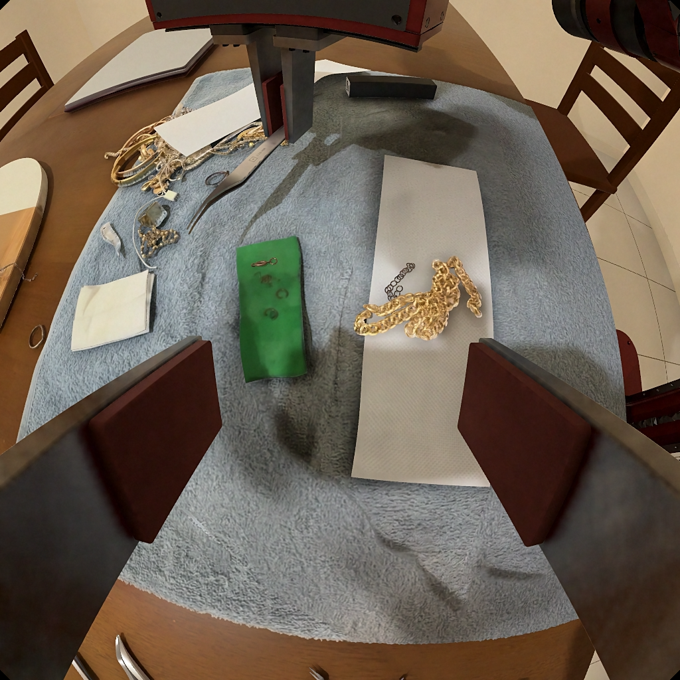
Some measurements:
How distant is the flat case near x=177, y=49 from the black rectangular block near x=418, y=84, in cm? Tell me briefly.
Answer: About 37.8 cm apart.
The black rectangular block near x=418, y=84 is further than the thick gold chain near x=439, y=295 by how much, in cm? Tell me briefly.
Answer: 7.3 cm.
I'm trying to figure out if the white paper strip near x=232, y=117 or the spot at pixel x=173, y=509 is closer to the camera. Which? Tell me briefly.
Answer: The spot at pixel x=173, y=509 is closer to the camera.
